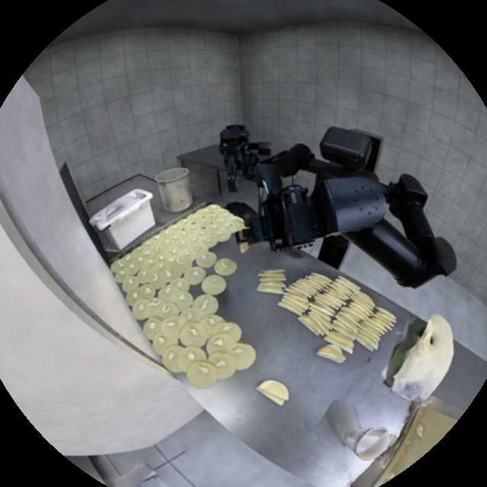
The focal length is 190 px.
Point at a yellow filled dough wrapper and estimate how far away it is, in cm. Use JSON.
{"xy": [218, 282], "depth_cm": 68.5}
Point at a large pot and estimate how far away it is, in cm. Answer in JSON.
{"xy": [181, 191], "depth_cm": 98.9}
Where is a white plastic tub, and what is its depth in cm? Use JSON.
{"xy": [124, 221], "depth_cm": 77.5}
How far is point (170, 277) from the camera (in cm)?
70.7
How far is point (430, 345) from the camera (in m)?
0.33
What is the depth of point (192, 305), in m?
0.61
